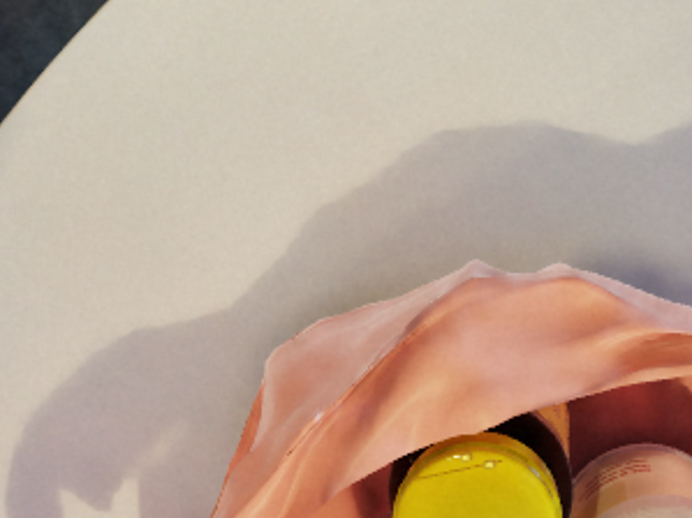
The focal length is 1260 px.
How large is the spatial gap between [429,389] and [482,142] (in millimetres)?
122

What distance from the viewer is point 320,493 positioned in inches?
11.69

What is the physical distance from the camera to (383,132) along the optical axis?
0.40m

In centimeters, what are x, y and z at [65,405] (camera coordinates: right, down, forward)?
(-9.1, 4.8, 42.5)

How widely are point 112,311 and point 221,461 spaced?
0.06m

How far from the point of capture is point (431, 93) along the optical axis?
15.58 inches

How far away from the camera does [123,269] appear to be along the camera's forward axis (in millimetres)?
417

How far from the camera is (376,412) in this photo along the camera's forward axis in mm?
298

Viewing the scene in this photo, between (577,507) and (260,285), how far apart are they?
0.12 m

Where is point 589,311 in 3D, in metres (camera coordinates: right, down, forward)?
(0.059, 0.013, 0.303)

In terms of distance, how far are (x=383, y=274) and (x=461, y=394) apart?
11.6 cm

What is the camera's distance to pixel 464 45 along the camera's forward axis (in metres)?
0.39

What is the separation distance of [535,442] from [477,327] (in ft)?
0.12

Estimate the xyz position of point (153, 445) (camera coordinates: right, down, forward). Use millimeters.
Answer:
(-63, 62, 423)

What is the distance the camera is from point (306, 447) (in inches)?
12.04

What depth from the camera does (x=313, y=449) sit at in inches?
12.04

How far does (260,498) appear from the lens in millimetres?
305
